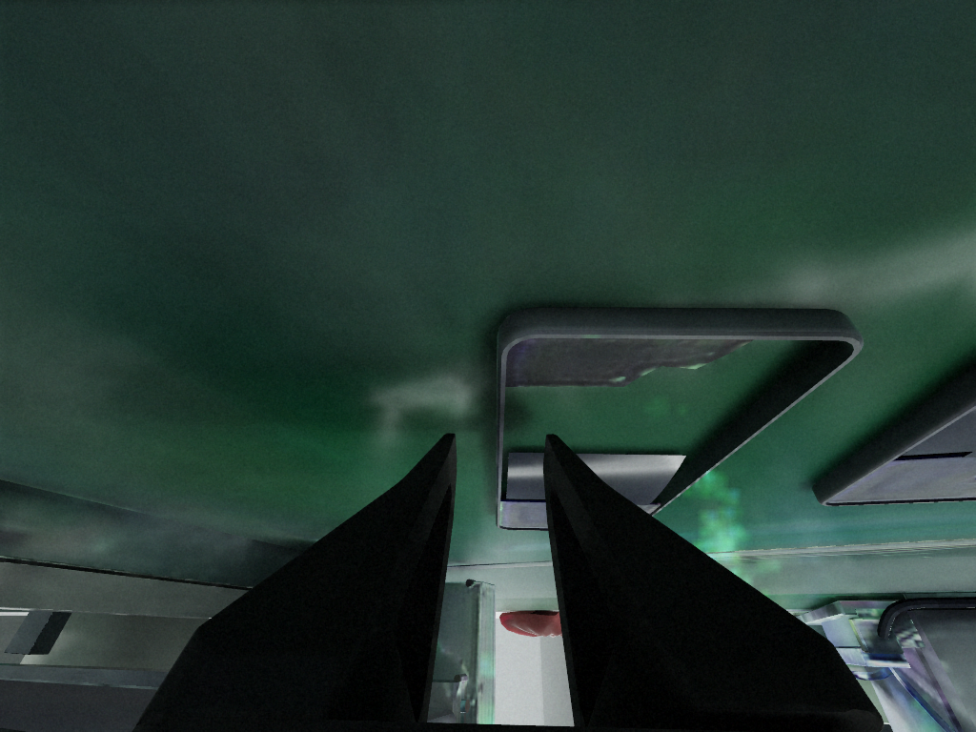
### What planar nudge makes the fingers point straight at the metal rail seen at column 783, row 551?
right by 210 millimeters, down by 172 millimeters

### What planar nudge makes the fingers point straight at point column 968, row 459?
right by 153 millimeters, down by 7 millimeters

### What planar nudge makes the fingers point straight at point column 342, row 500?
left by 82 millimeters, down by 81 millimeters

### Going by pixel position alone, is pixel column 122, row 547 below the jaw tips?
yes

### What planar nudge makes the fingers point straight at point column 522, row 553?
right by 22 millimeters, down by 203 millimeters

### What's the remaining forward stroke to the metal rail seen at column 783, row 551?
around 87 millimeters

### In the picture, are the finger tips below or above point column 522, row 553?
above

